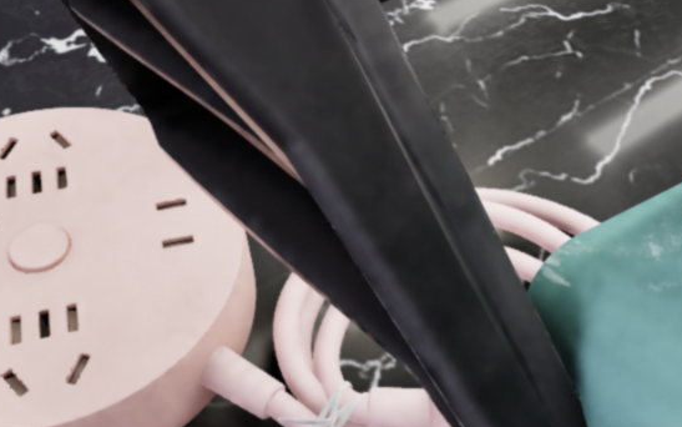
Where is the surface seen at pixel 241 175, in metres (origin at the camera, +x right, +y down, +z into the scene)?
(-0.011, -0.004, 0.100)

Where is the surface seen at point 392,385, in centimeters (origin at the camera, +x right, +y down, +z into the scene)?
(1.4, 4.6, 23.3)

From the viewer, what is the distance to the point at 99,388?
0.20m

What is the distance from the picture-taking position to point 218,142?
0.341ft

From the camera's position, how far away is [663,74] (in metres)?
0.31

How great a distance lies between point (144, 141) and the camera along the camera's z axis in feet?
0.82

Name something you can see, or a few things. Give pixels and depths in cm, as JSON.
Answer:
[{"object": "pink round power strip", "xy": [109, 296], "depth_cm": 21.8}]

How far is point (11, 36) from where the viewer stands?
0.33m

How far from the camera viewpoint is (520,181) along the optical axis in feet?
0.91

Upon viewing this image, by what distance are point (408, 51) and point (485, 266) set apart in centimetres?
26.9

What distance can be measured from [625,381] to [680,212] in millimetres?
20

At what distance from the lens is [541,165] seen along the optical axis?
11.04 inches

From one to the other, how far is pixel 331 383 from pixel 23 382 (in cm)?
7.0

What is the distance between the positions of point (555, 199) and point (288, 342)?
0.332 feet

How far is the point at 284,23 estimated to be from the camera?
54 mm
